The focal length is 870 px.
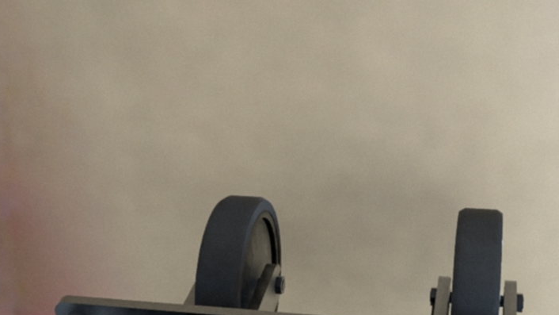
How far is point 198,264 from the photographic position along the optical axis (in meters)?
0.863

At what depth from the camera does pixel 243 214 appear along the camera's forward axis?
88.8 cm

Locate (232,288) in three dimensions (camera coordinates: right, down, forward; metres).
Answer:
(-0.046, 0.128, 0.849)

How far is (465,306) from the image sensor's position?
79.4 cm

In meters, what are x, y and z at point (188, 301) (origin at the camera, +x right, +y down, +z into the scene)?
(-0.093, 0.147, 0.885)

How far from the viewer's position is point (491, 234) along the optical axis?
822 millimetres

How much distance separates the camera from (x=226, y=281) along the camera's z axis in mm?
850

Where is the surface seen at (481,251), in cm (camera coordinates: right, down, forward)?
(19.1, 8.8, 81.0)

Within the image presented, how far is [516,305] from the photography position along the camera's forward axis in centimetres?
83.5

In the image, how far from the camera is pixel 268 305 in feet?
2.951

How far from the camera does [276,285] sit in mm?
923

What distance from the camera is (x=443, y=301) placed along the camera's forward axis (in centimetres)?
84.8
